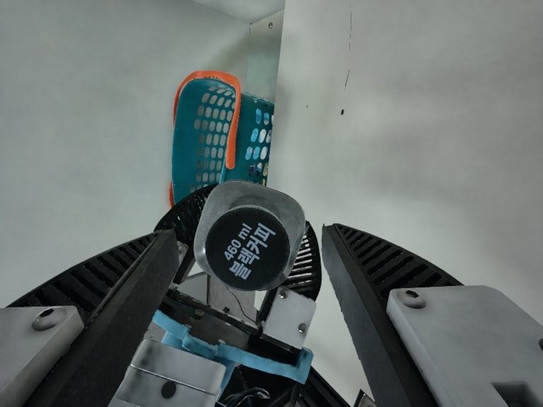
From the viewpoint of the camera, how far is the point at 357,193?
28.5 cm

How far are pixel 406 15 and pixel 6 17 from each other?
1.895ft

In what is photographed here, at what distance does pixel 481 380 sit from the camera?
46 mm

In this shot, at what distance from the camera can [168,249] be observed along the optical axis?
0.12m

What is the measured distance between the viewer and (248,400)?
35.0 cm

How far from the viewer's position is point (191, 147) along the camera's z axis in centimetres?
58.5

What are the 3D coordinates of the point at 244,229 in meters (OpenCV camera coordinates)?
(-0.012, 0.012, 0.107)

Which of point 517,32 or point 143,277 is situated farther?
point 517,32

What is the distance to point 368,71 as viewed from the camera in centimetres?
25.9

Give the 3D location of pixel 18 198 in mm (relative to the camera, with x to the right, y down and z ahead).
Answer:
(-470, -9, 448)

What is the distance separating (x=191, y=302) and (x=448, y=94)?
0.909 ft

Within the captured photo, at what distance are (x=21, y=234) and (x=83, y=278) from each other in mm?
557

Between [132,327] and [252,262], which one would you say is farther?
[252,262]

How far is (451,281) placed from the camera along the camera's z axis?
8.3cm

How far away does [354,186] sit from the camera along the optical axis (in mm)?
287

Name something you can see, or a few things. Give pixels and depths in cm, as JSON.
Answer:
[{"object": "teal basket", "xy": [188, 97], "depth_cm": 53.1}]

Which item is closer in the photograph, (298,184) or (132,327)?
(132,327)

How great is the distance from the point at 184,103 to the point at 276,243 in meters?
0.53
